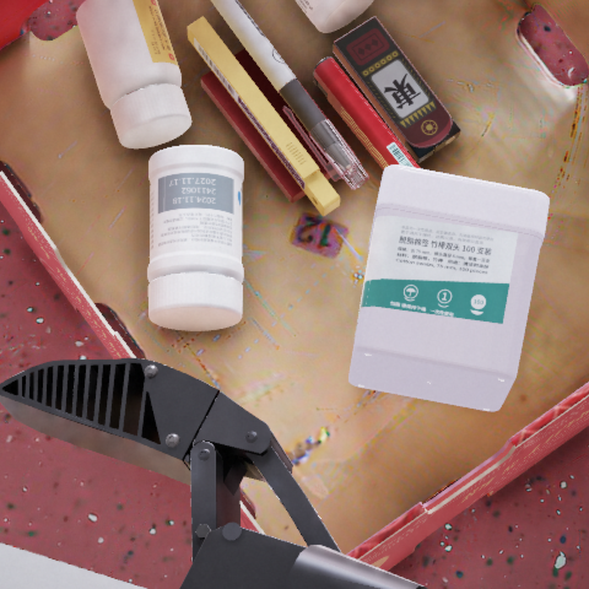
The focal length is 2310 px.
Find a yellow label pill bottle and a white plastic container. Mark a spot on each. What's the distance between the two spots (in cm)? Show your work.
Yellow label pill bottle: at (139, 47), depth ≈ 99.4 cm
White plastic container: at (461, 333), depth ≈ 92.9 cm
Gap in the image plane ≈ 18.2 cm
Depth gap = 99.4 - 92.9 = 6.5 cm
Straight-line distance = √(gap in the image plane² + depth gap²) = √(18.2² + 6.5²) = 19.3 cm
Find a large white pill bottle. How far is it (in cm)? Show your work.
Position in the image: (200, 216)
Edges: (195, 272), (197, 144)
Size in the image = √((197 - 195)² + (272 - 144)²) = 128 px
True size ≈ 5.6 cm
Depth = focal length × true size / size in the image = 2310 × 5.6 / 128 = 101.1 cm
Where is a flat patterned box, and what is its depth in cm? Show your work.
Position in the image: (420, 111)
Edges: (351, 30), (440, 148)
Size in the image = √((440 - 351)² + (148 - 30)²) = 148 px
True size ≈ 6.7 cm
Depth = focal length × true size / size in the image = 2310 × 6.7 / 148 = 104.6 cm
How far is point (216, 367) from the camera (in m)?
0.99
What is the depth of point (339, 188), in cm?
101.8
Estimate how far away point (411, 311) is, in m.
0.93
